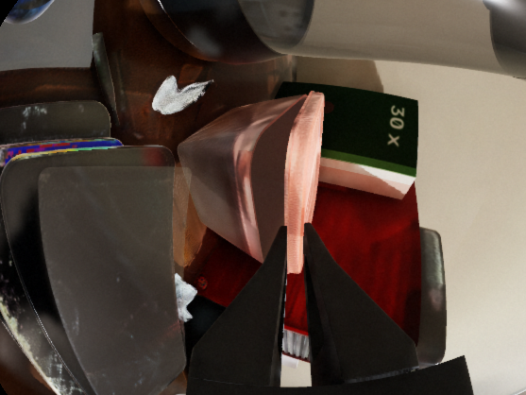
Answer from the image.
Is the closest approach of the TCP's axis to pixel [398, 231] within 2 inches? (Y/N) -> N
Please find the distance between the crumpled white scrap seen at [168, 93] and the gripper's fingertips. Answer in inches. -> approx. 4.0 inches
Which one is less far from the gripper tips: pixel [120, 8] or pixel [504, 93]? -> pixel [120, 8]
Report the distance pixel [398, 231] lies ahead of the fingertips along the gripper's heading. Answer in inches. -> approx. 2.5 inches
